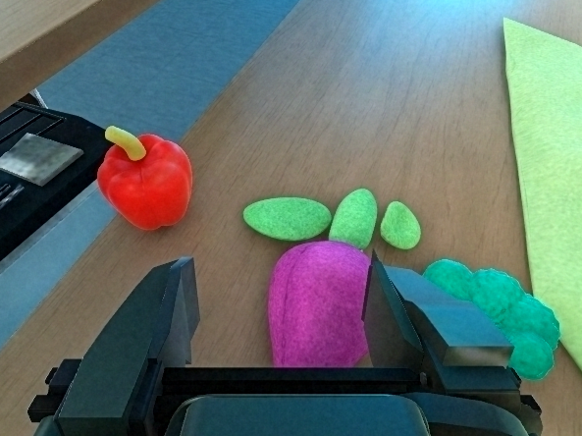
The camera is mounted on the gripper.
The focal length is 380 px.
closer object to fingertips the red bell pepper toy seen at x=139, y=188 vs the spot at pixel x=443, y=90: the red bell pepper toy seen at x=139, y=188
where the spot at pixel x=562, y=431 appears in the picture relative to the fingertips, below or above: below
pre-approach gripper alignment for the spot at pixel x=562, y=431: 5 inches to the right, 3 inches down
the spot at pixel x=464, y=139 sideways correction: 5 inches to the right
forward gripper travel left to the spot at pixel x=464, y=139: 7 inches
